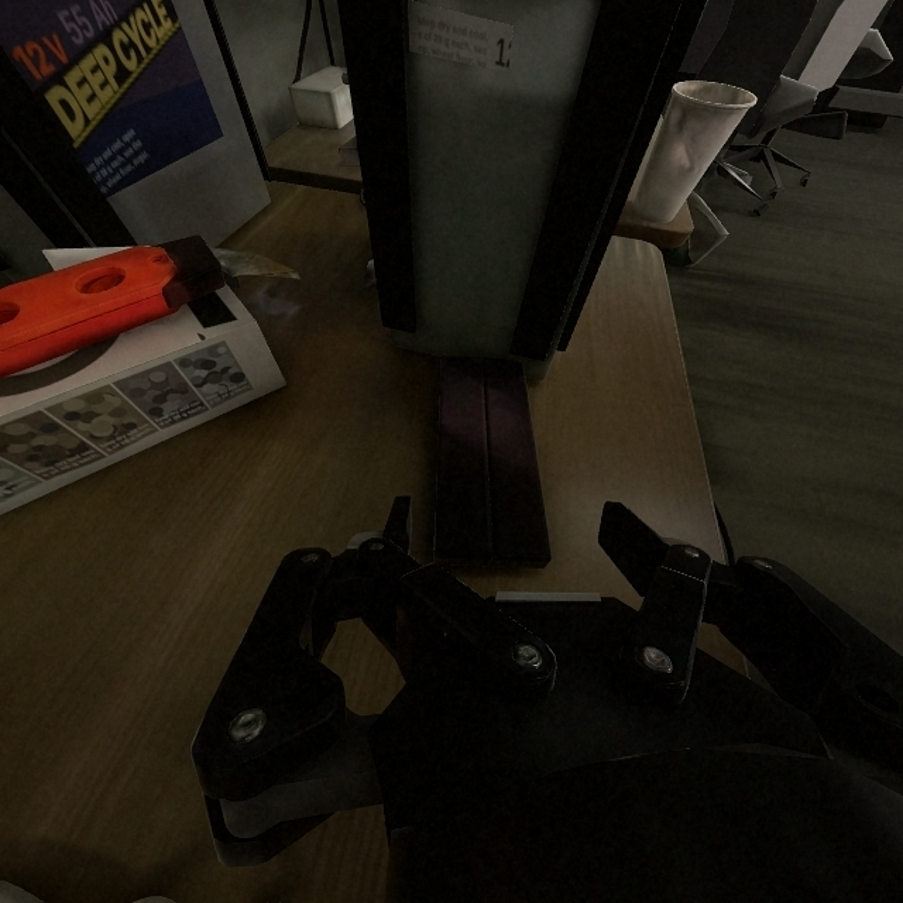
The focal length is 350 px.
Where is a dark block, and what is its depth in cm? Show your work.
Pixel: (488, 493)
Edges: (437, 459), (537, 463)
Span in the image = √((537 − 437)² + (463 − 459)²) = 100 px
True span ≈ 6.3 cm
Depth = focal length × true span / span in the image = 350 × 6.3 / 100 = 22.1 cm
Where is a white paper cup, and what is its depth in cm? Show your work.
Pixel: (679, 154)
Edges: (659, 129), (709, 165)
Span in the image = √((709 − 659)² + (165 − 129)²) = 62 px
True span ≈ 6.9 cm
Depth = focal length × true span / span in the image = 350 × 6.9 / 62 = 39.0 cm
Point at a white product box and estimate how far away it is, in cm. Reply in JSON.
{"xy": [216, 347], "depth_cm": 21.7}
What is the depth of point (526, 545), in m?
0.194
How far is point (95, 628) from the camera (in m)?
0.176
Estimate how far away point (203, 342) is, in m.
0.210
